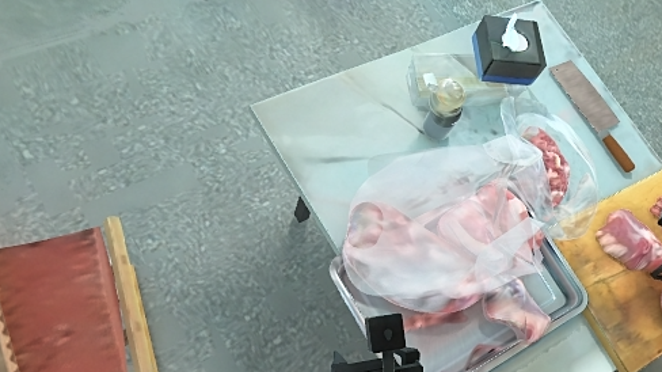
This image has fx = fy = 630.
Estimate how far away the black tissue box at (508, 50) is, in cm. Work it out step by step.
True span ≈ 14.5 cm
Edges: (473, 47), (543, 53)
Span in pixels = √((543 − 473)² + (53 − 47)²) = 70 px
Depth = focal length × true span ÷ span in pixels = 630 × 14.5 ÷ 70 = 130.5 cm
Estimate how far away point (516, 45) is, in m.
1.289
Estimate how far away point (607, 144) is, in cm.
142.6
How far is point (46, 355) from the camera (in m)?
1.110
